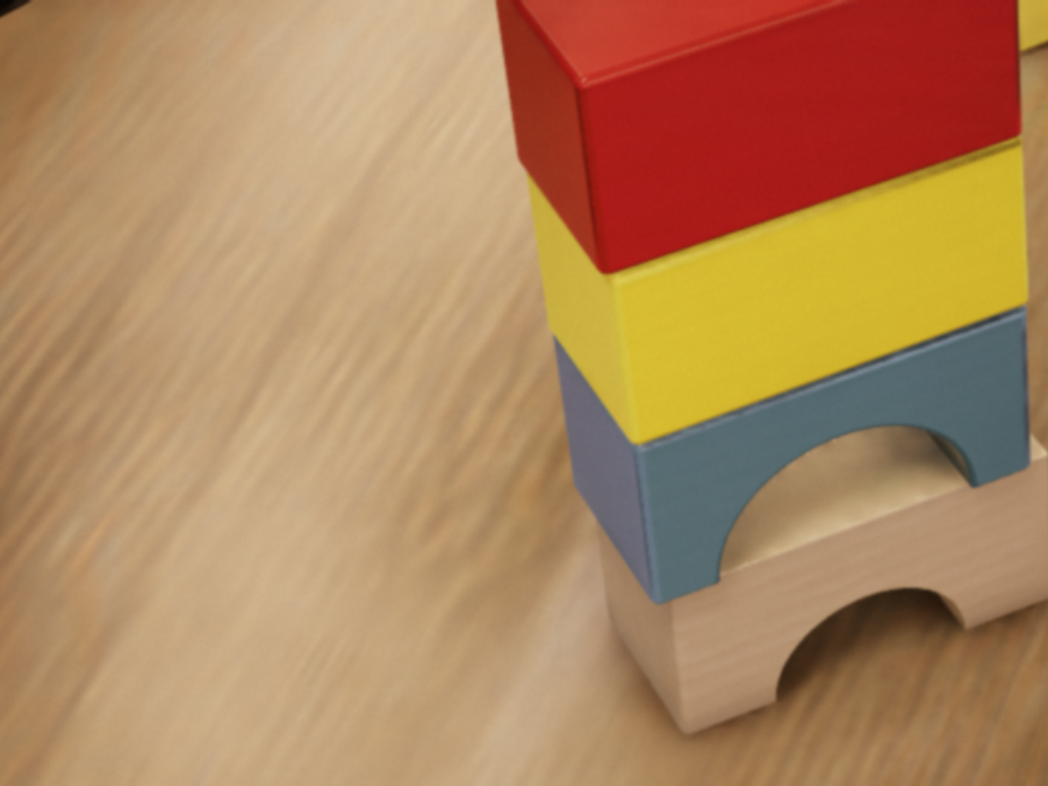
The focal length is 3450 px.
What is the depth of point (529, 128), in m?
0.453
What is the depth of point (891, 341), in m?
0.469
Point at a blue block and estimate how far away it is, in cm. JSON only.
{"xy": [673, 475], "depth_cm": 46.7}
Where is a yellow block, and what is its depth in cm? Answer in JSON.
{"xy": [927, 238], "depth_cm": 46.2}
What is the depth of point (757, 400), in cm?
46.5
